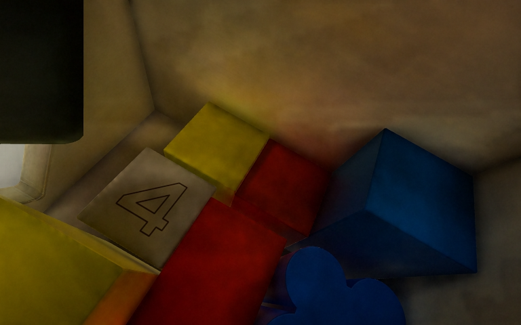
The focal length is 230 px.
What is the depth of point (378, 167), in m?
0.061
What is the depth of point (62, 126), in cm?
4.2
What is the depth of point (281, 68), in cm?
7.0
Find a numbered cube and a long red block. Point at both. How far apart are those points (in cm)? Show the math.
Numbered cube: pixel (152, 191), depth ≈ 7.4 cm
Long red block: pixel (231, 259), depth ≈ 6.9 cm
Difference across the image ≈ 3.3 cm
Depth difference = 7.4 - 6.9 = 0.5 cm
Total distance = √(difference across the image² + depth difference²) = √(3.3² + 0.5²) = 3.3 cm
